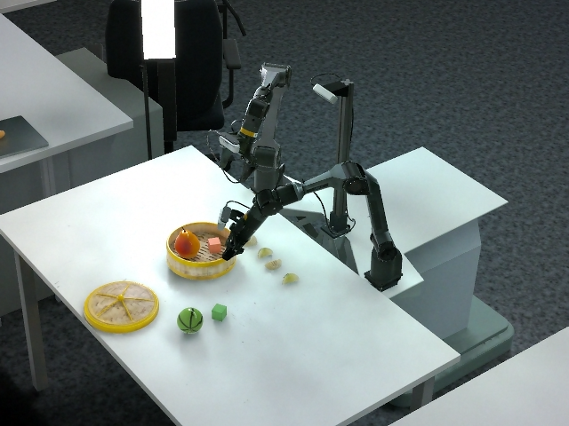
I'm trying to figure out how much farther back the dark grey slab at pixel (15, 136) is than the bamboo steamer lid at pixel (113, 309). Any idea? approx. 0.83 m
What's the difference between how far point (11, 64) is and how far point (195, 423) is from the camera? approx. 1.62 m
Is the green toy watermelon at pixel (188, 320) in excess of 4 m from the lens? no
Could you check which is nearer to the camera, the orange pear at pixel (191, 243) or point (420, 154)? the orange pear at pixel (191, 243)
depth of point (287, 71) approx. 3.71 m
How far into the scene is point (63, 251), counting from the camera? approx. 3.54 m
Tell me the distance from the viewpoint to point (460, 217). approx. 3.79 m
